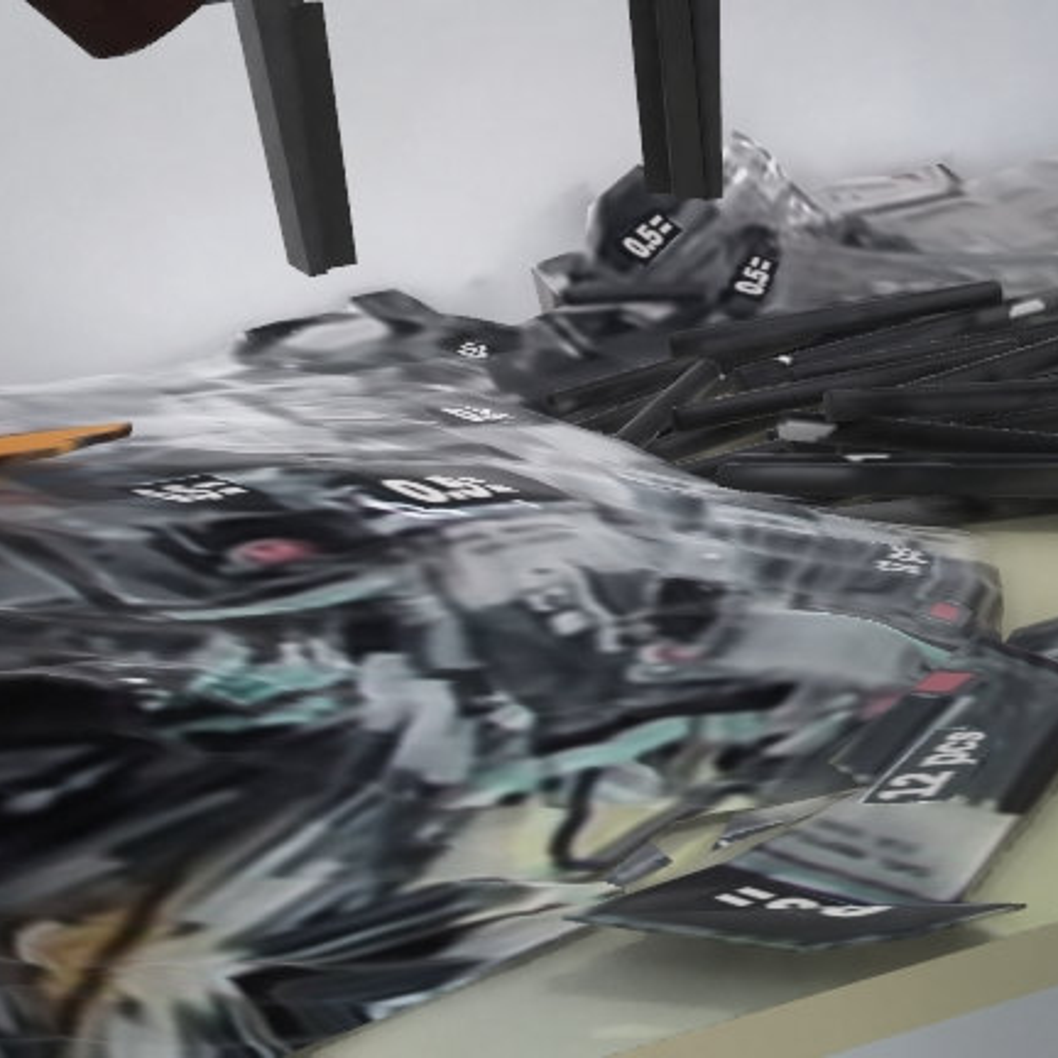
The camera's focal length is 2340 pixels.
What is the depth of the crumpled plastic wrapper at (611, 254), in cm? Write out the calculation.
True span ≈ 7.0 cm
Edge pixels: (539, 295), (675, 219)
Span in pixels = sqrt((675 - 539)^2 + (295 - 219)^2) = 156 px
Depth = focal length * true span / span in pixels = 2340 * 7.0 / 156 = 105.0 cm
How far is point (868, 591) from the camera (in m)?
0.707
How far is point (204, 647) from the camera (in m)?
0.667
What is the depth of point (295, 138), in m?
0.537
